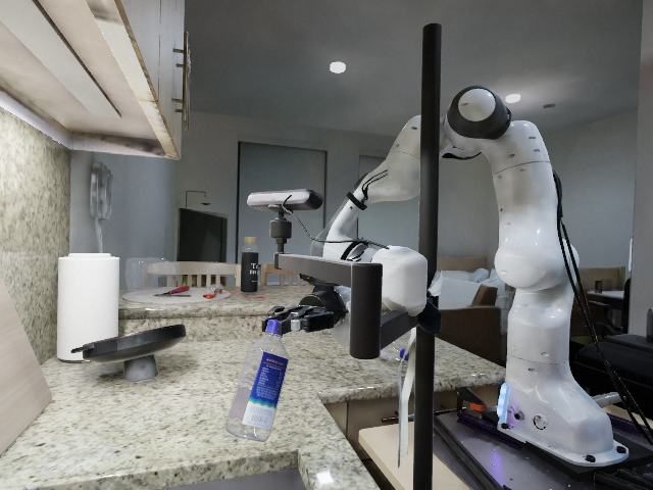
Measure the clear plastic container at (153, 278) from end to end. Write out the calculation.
Real size ≈ 19.7 cm
Edge pixels: (124, 275), (177, 275)
Size in the image = 177 - 124 = 53 px
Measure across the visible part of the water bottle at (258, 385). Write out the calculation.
Real size ≈ 6.9 cm
Edge pixels: (238, 380), (281, 391)
Size in the image = √((281 - 238)² + (391 - 380)²) = 44 px
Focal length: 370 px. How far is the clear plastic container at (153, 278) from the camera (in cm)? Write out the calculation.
Distance from the camera = focal length × real size / size in the image = 370 × 19.7 / 53 = 137.5 cm
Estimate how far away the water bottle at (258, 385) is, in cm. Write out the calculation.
Distance from the camera = focal length × real size / size in the image = 370 × 6.9 / 44 = 58.0 cm
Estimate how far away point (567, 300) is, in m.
0.744
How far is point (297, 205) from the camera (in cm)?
60.0
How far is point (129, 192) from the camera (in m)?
2.048
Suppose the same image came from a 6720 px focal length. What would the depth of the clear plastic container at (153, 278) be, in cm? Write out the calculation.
Distance from the camera = focal length × real size / size in the image = 6720 × 19.7 / 53 = 2497.8 cm
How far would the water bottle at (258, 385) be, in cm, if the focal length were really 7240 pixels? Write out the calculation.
Distance from the camera = focal length × real size / size in the image = 7240 × 6.9 / 44 = 1135.4 cm
